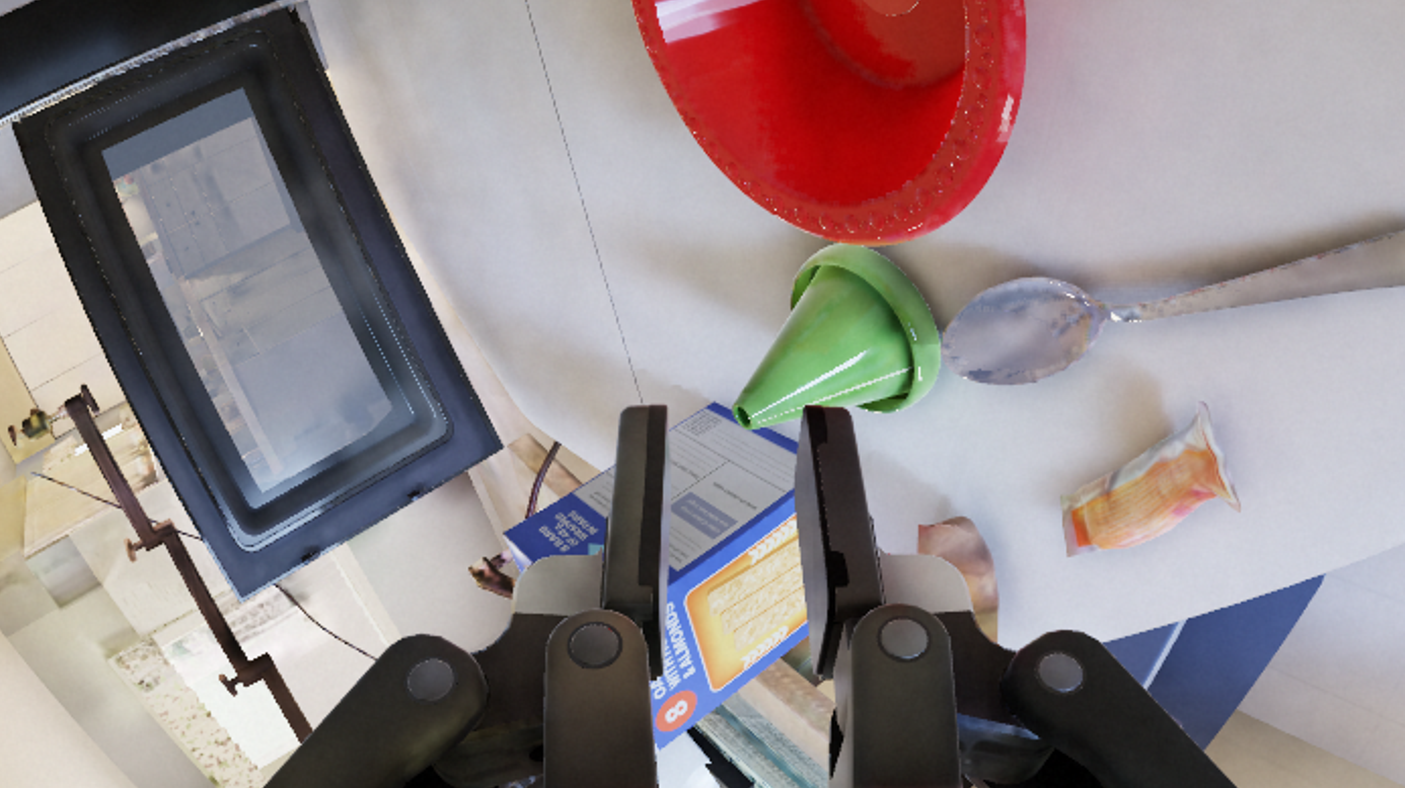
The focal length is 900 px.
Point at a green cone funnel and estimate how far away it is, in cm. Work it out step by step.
Pixel: (870, 353)
Opposite edges: (782, 326), (924, 395)
Size in pixels = √((924 − 782)² + (395 − 326)²) = 158 px
Physical size ≈ 6.0 cm
Distance = focal length × physical size ÷ size in pixels = 900 × 6.0 ÷ 158 = 34.2 cm
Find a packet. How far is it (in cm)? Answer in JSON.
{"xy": [1140, 491], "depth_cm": 26.1}
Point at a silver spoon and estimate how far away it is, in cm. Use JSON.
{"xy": [1034, 337], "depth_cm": 27.5}
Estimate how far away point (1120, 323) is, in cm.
25.3
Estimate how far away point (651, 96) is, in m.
0.398
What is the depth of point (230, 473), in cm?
68.0
